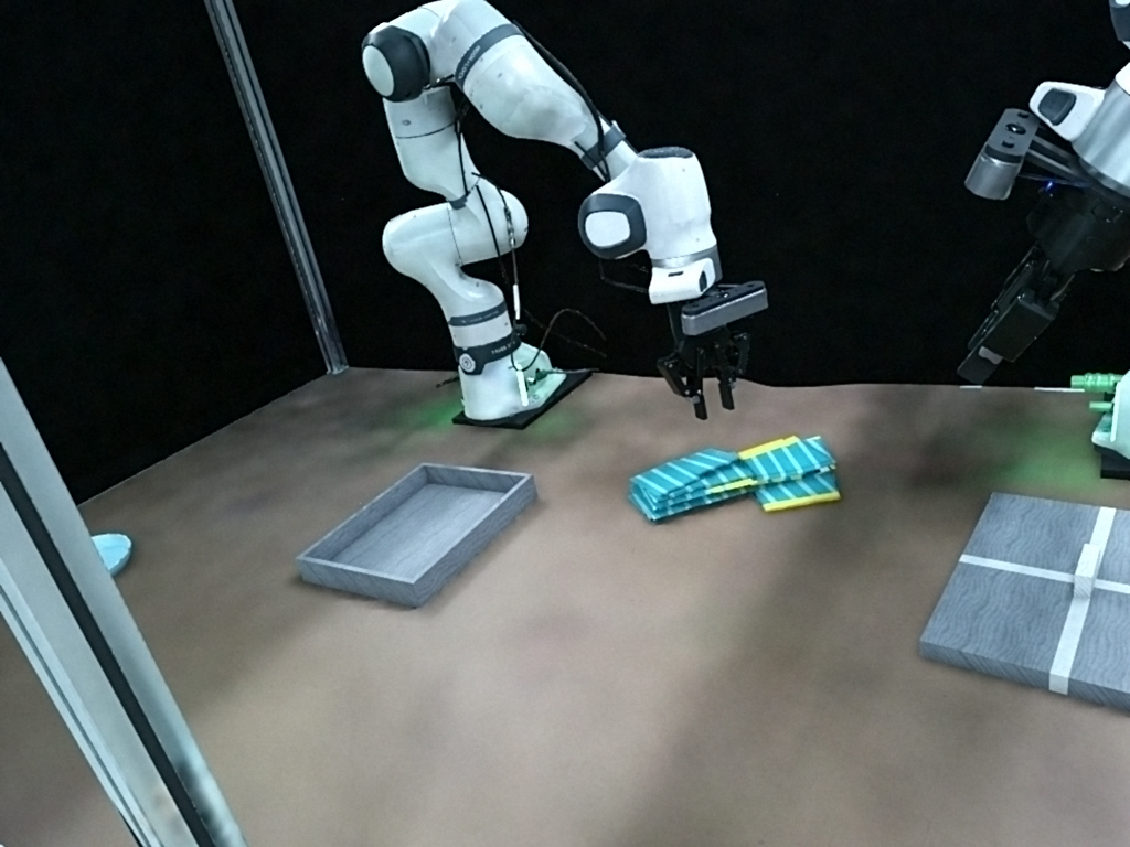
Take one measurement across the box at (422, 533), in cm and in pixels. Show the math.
Physical size ≈ 29.9 cm
Edge pixels: (347, 591), (505, 472)
Apparent size = √((505 - 347)² + (591 - 472)²) = 198 px
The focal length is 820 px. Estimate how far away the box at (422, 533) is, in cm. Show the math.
Depth = focal length × physical size / apparent size = 820 × 29.9 / 198 = 123.8 cm
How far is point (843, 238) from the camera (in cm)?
131.2
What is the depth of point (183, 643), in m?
1.09
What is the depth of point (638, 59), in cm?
136.4
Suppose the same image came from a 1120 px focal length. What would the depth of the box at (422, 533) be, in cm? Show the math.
Depth = focal length × physical size / apparent size = 1120 × 29.9 / 198 = 169.1 cm
